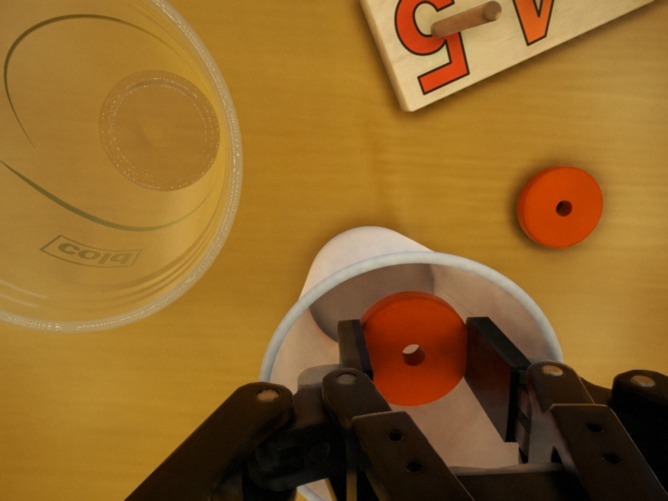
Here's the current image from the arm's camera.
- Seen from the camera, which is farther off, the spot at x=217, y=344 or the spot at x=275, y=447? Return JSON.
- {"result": "spot at x=217, y=344"}
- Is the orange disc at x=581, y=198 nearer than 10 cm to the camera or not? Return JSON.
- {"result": false}
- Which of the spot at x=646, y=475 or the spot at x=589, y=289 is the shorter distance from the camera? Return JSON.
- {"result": "spot at x=646, y=475"}
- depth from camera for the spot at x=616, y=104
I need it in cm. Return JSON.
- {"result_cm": 24.2}
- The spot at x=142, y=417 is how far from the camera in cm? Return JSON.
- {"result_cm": 26.6}
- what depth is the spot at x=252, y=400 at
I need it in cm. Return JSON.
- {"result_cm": 11.4}
